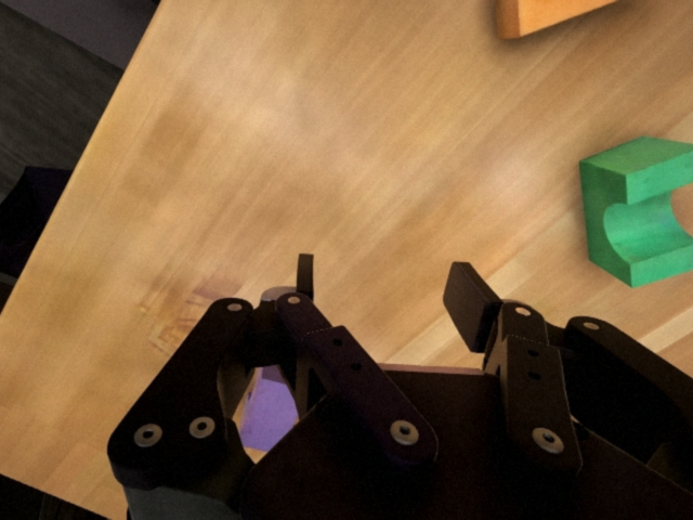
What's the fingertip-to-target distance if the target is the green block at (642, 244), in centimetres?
17.3 centimetres away.
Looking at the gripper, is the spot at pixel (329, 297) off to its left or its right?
Left, as far as I can tell.
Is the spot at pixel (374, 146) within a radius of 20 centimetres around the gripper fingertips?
Yep
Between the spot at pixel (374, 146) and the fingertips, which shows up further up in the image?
The spot at pixel (374, 146) is further up in the image.
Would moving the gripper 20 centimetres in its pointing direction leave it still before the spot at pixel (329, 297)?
Nope
